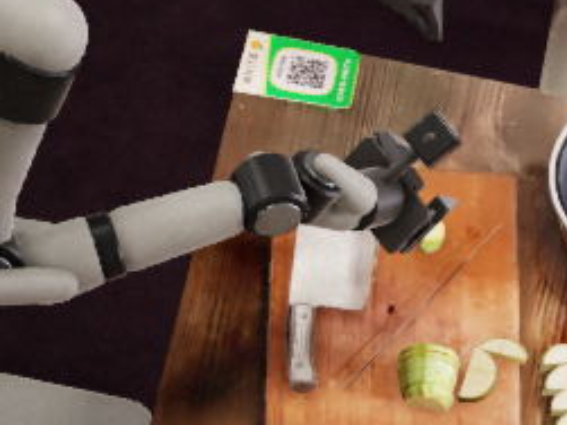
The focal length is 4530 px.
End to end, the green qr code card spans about 12 cm.
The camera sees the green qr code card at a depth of 479 cm.
